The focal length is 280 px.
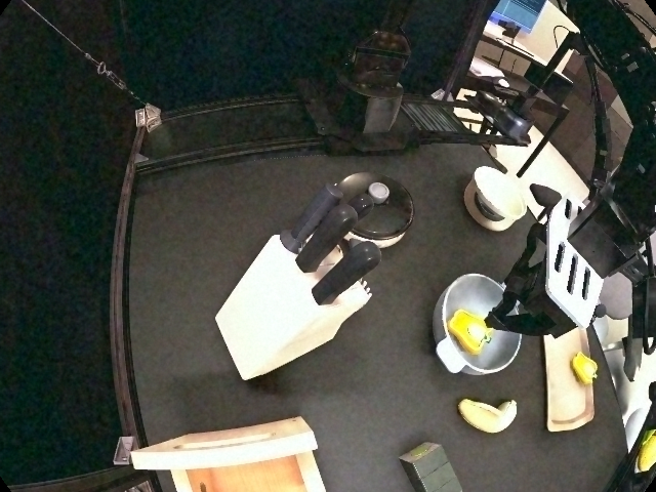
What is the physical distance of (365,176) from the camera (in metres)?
0.38

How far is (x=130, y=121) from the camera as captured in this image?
1.305 feet

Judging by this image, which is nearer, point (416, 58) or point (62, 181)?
point (62, 181)

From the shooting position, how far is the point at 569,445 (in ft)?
0.75

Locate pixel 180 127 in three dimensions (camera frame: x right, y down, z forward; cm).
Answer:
(-29.5, -23.7, 46.5)

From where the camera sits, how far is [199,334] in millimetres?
276

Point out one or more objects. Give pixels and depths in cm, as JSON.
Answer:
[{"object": "kitchen knife", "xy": [329, 228], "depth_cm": 17.3}, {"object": "black knife handle", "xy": [329, 291], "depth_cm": 17.0}, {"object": "grey-green block", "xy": [424, 484], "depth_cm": 18.7}, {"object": "yellow vegetable", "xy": [473, 326], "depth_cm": 29.8}]

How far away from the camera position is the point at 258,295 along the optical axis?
212 mm

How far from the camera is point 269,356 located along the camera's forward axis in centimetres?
20.8

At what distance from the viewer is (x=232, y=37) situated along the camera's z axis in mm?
401

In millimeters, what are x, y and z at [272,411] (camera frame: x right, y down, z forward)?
(-58, 171, 246)

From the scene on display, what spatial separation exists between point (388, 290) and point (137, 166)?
44.3cm

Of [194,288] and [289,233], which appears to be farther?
[194,288]

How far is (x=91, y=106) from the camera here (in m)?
0.24

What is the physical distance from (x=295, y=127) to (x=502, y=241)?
438 mm

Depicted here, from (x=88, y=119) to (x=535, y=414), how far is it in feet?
2.40

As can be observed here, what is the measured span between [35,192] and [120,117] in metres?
0.29
